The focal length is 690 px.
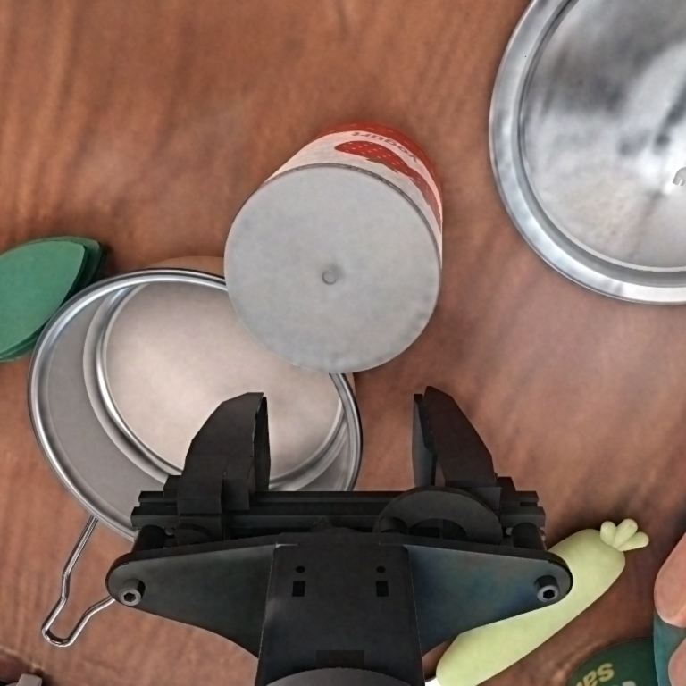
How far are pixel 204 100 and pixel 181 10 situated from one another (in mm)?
22

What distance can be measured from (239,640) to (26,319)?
0.356ft

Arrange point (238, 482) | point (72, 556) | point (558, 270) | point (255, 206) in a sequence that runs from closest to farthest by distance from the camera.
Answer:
point (255, 206), point (238, 482), point (558, 270), point (72, 556)

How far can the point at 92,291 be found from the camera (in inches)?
7.15

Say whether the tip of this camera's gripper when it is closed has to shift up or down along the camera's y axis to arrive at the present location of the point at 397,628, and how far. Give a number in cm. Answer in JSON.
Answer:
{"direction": "down", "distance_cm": 2.7}

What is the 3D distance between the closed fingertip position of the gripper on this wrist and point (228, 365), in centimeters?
4.1

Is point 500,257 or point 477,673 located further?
point 477,673

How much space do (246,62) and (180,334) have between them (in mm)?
84

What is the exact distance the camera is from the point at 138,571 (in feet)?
0.494

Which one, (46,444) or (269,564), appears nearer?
(269,564)

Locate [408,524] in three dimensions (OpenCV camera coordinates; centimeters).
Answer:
(1.5, 4.1, 15.8)

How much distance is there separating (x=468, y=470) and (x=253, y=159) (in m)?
0.101

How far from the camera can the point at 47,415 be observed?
20.5 cm

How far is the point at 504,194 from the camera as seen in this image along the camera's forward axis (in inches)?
7.12

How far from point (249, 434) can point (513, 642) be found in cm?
12.4

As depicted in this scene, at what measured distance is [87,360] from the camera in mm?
222

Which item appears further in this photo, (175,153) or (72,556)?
(72,556)

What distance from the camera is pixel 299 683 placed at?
0.352ft

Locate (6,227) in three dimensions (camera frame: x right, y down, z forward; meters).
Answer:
(-0.103, -0.035, 0.211)

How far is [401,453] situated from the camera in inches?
8.90

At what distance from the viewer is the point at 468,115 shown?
179mm

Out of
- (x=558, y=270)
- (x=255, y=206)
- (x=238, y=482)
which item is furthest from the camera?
(x=558, y=270)

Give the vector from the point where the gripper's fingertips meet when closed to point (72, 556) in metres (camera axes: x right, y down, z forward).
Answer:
(-0.089, 0.045, 0.017)

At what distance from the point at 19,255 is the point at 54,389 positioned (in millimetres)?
40

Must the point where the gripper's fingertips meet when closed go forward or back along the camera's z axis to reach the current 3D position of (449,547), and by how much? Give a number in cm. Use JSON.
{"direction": "back", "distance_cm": 6.3}

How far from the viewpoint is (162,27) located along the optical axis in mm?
180

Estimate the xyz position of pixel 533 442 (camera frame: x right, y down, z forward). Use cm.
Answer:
(6.0, 3.1, 21.8)
